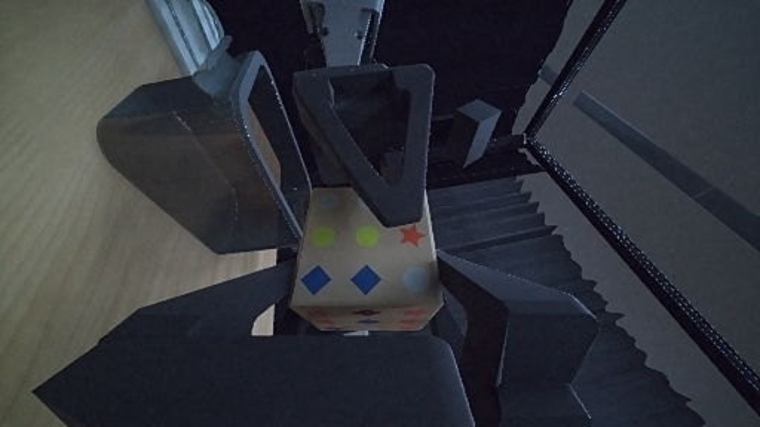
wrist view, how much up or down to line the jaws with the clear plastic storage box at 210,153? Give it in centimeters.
up by 4.2
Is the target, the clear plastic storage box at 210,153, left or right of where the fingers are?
left
